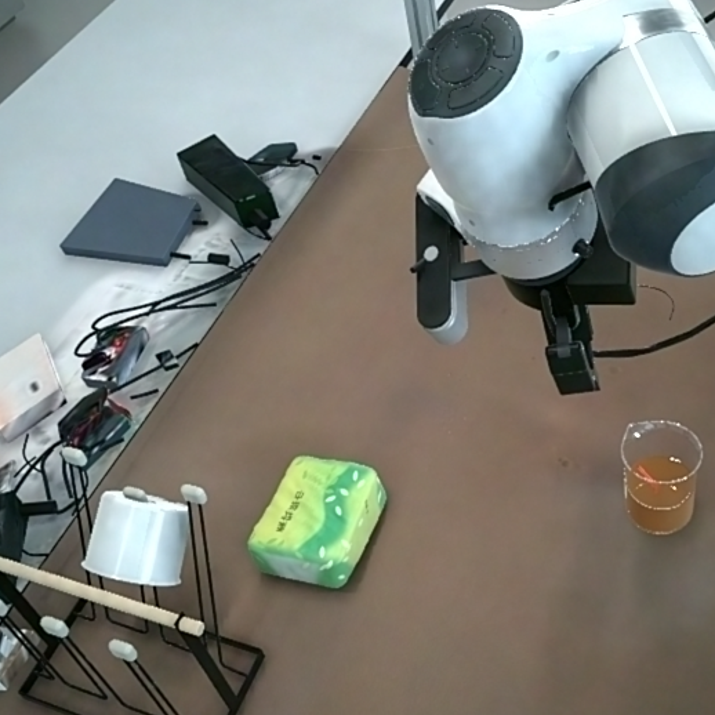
Operator: Who's closer to the camera, the white carton at (17, 406) or the white cup at (145, 550)?
Robot: the white cup
Operator: The spot at (267, 485) — depth in millimeters?
Robot: around 1161 millimeters
Operator: hey which is further back, the clear measuring cup at (678, 474) or the black wire rack at (51, 630)
Robot: the clear measuring cup
Operator: Checking: how far is the small computer at (126, 229) from my camera right now in millimeters?
Robot: around 1526 millimeters
Operator: Give me the depth of the big adapter at (251, 210). (in millimeters)
Robot: around 1487 millimeters
